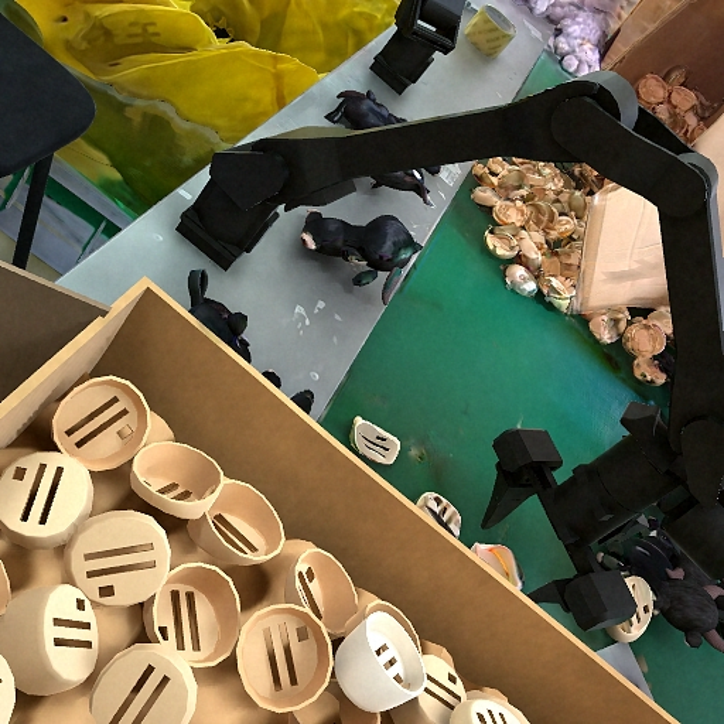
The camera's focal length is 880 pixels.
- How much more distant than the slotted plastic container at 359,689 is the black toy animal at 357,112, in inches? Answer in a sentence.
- It's 24.1 inches deeper.
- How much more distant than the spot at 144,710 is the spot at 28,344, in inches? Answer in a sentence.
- It's 2.8 inches deeper.
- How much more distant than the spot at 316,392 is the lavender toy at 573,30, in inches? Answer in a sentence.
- It's 47.8 inches deeper.
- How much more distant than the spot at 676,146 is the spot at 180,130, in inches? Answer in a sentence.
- It's 29.3 inches deeper.
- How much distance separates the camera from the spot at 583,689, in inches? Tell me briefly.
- Somewhere near 24.3 inches.
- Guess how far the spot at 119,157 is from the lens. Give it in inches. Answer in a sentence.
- The spot at 119,157 sits about 61.9 inches away.
